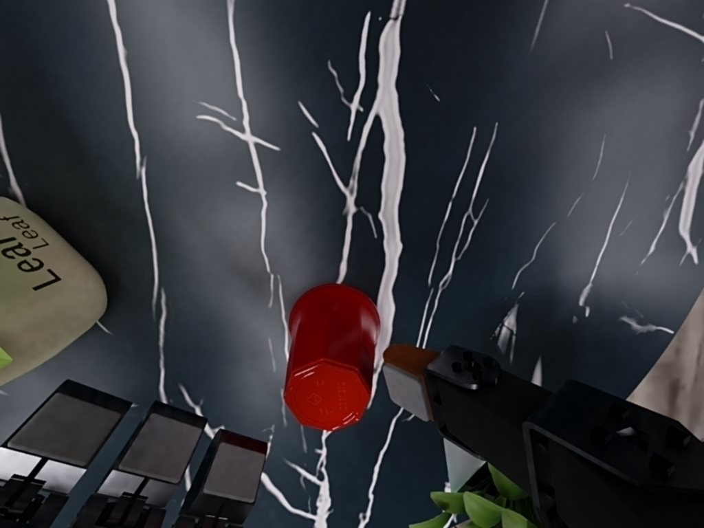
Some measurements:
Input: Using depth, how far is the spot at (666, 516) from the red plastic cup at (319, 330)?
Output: 13.9 cm
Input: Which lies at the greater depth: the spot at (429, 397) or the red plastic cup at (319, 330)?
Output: the red plastic cup at (319, 330)
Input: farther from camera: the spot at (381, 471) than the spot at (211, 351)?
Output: yes
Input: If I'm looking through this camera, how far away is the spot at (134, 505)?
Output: 11.7 cm
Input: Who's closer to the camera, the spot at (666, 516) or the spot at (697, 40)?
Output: the spot at (666, 516)
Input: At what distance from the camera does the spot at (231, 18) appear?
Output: 15.8 cm
